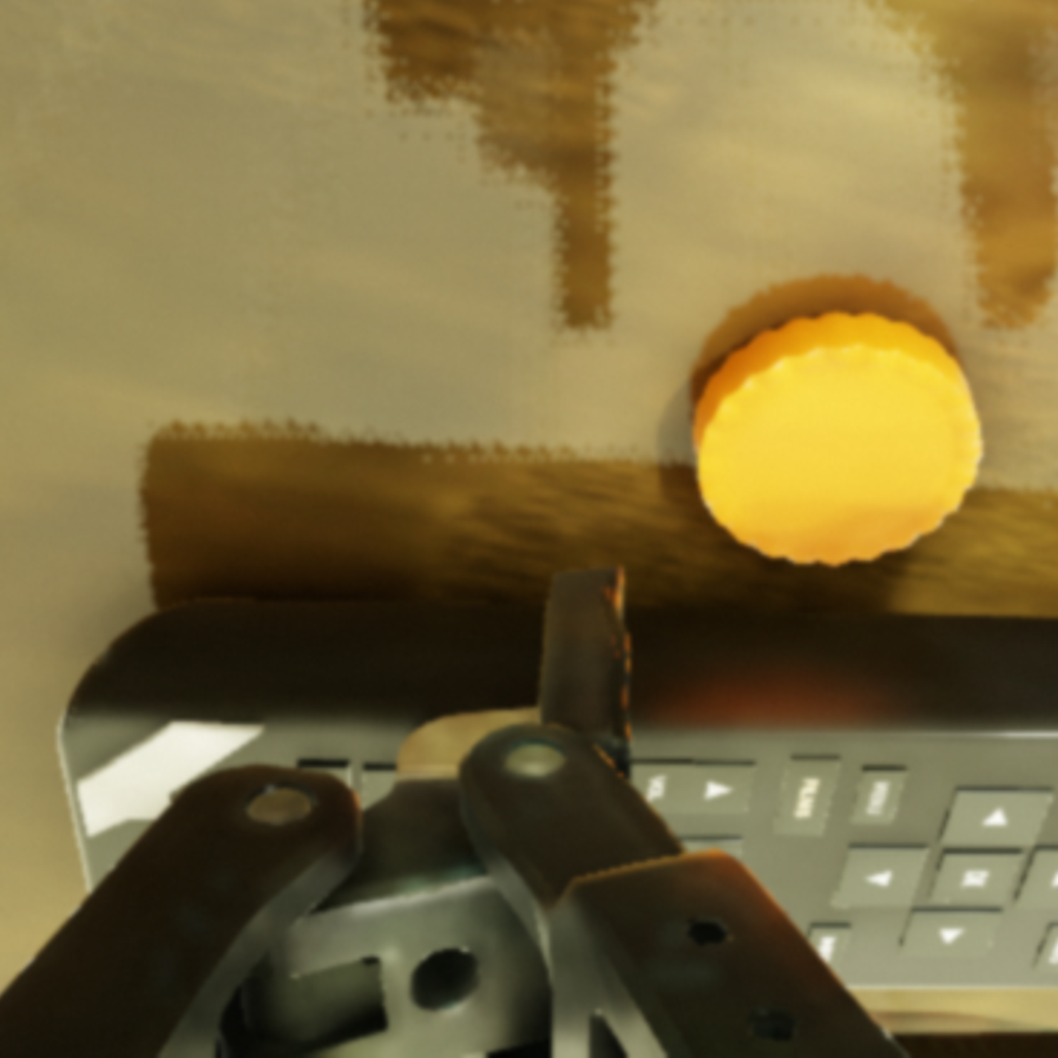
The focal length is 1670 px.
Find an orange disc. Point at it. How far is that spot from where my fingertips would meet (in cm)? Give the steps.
Where the fingertips would meet: pixel (869, 641), depth ≈ 17.2 cm
Orange disc: pixel (881, 441), depth ≈ 18.6 cm
Forward = object depth - fingertip depth = 18.6 - 17.2 = 1.4 cm
Right of the fingertips ≈ 0.4 cm
Down from the fingertips ≈ -2.1 cm
Distance = sqrt(forward^2 + right^2 + down^2) = sqrt(1.4^2 + 0.4^2 + (-2.1)^2) = 2.6 cm
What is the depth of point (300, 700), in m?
0.19
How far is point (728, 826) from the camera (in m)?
0.20
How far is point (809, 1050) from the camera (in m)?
0.09
